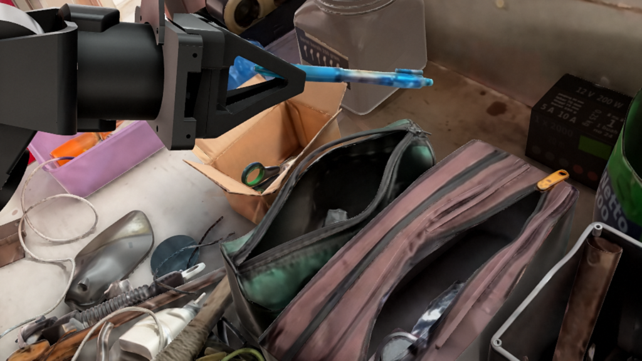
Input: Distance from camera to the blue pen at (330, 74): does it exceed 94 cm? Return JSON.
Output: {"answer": false}
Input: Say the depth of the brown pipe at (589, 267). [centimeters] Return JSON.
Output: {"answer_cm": 43}
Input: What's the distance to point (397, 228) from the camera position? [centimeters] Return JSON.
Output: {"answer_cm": 48}
